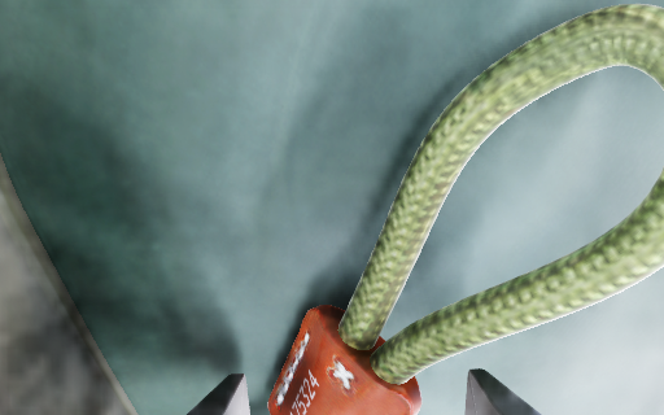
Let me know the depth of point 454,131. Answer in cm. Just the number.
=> 7.9
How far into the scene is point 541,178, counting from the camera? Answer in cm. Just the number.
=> 9.8
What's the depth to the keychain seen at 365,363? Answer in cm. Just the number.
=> 9.7
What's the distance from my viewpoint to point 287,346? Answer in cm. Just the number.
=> 11.6
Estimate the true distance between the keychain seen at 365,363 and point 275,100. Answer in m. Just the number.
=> 0.046
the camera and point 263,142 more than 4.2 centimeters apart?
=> yes
